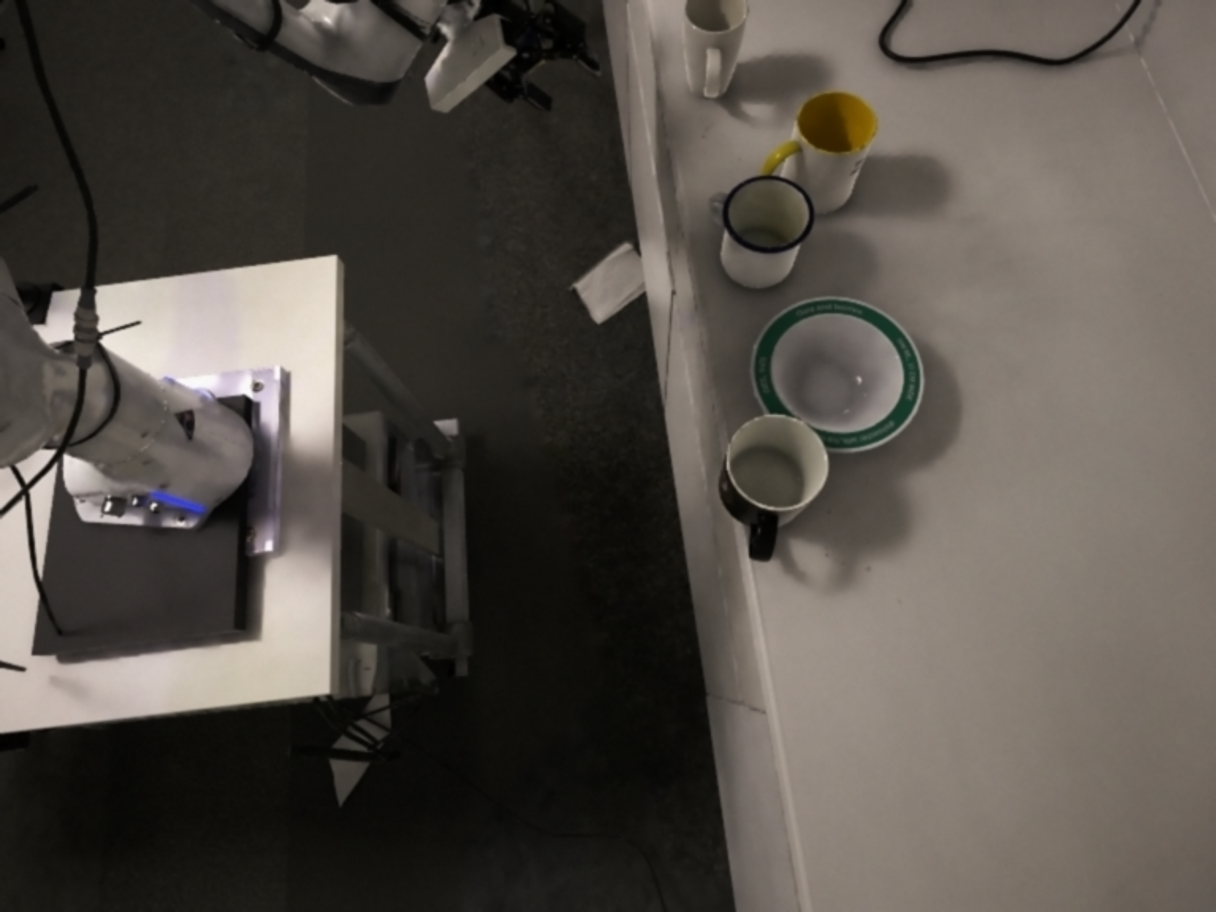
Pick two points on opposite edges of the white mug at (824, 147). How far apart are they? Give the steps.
Actual size ≈ 8.5 cm
Opposite edges: (794, 127), (859, 170)
Size in pixels = sqrt((859 - 794)^2 + (170 - 127)^2) = 78 px
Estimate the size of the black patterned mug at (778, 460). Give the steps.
Actual size ≈ 11.6 cm
Opposite edges: (736, 519), (805, 424)
Size in pixels = sqrt((805 - 736)^2 + (519 - 424)^2) = 117 px
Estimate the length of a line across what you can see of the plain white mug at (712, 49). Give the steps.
Actual size ≈ 6.4 cm
Opposite edges: (684, 49), (740, 49)
Size in pixels = 740 - 684 = 56 px
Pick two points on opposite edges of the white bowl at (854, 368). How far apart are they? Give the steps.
Actual size ≈ 16.8 cm
Opposite edges: (764, 327), (914, 416)
Size in pixels = sqrt((914 - 764)^2 + (416 - 327)^2) = 174 px
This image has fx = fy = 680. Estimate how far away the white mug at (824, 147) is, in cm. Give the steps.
Depth = focal length * actual size / size in pixels = 680 * 8.5 / 78 = 74.1 cm
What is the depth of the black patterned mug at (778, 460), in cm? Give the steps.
Depth = focal length * actual size / size in pixels = 680 * 11.6 / 117 = 67.4 cm
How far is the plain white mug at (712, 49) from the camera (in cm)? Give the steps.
Depth = focal length * actual size / size in pixels = 680 * 6.4 / 56 = 77.7 cm
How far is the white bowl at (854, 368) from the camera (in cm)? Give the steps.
Depth = focal length * actual size / size in pixels = 680 * 16.8 / 174 = 65.7 cm
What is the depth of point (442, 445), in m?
1.470
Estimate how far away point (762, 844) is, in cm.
81.3
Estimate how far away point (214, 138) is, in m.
2.019
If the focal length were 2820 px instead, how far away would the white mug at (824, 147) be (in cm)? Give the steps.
Depth = focal length * actual size / size in pixels = 2820 * 8.5 / 78 = 307.3 cm
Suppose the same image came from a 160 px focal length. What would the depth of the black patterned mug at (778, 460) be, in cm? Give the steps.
Depth = focal length * actual size / size in pixels = 160 * 11.6 / 117 = 15.9 cm
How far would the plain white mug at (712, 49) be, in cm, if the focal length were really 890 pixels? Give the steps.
Depth = focal length * actual size / size in pixels = 890 * 6.4 / 56 = 101.7 cm
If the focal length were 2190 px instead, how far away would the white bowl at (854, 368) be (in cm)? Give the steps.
Depth = focal length * actual size / size in pixels = 2190 * 16.8 / 174 = 211.4 cm
